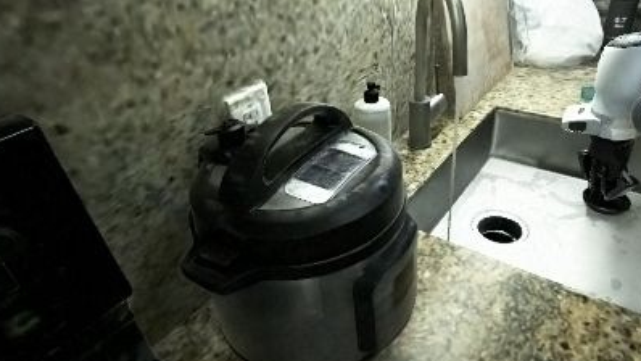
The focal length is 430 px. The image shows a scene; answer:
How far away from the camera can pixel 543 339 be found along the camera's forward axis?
0.50 metres

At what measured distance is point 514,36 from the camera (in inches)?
49.06

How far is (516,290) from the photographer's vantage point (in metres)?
0.56

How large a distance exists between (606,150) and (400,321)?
1.925 feet

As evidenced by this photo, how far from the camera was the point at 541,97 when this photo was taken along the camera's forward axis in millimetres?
1046

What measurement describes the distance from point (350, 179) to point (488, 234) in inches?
26.55

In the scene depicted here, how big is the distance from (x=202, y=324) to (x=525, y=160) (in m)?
0.86

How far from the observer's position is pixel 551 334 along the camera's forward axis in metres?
0.51

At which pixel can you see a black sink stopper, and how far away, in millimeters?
(624, 203), 855 millimeters

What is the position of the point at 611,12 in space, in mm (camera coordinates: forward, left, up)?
(1214, -875, 506)

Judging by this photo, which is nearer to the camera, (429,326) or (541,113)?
(429,326)

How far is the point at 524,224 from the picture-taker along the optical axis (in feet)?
2.95

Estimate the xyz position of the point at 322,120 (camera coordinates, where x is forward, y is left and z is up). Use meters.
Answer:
(0.478, -0.004, 0.069)

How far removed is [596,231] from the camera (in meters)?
0.85

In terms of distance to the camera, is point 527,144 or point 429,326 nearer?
point 429,326

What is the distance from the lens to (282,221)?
36.6 cm

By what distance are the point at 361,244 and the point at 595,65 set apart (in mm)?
1178

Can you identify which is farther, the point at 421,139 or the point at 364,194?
the point at 421,139
